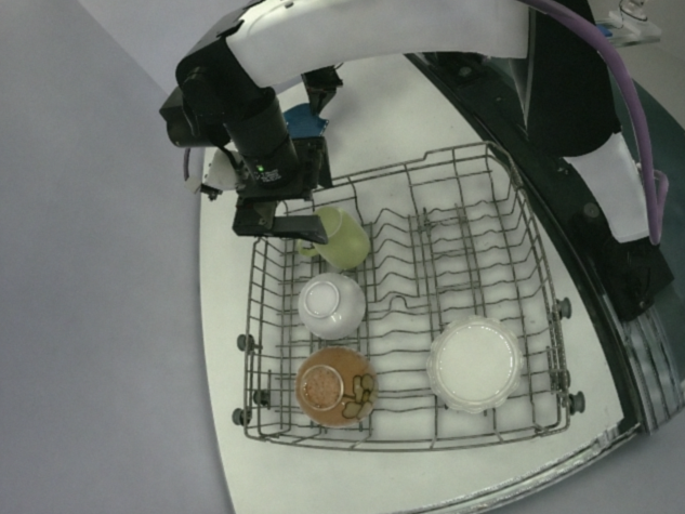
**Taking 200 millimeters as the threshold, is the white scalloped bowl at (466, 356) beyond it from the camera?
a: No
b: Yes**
b

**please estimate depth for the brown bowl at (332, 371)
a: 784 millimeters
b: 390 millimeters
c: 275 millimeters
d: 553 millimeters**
b

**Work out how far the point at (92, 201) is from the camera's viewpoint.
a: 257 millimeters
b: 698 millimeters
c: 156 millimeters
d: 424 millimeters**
d

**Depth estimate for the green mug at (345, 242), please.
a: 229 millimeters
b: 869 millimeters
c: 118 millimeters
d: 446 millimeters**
d

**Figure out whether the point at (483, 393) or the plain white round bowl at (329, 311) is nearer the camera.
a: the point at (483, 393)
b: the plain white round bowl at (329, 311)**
a

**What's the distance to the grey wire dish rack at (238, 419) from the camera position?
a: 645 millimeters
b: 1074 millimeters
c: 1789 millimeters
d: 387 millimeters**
d

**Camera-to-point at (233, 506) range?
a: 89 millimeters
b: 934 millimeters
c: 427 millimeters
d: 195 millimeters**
c

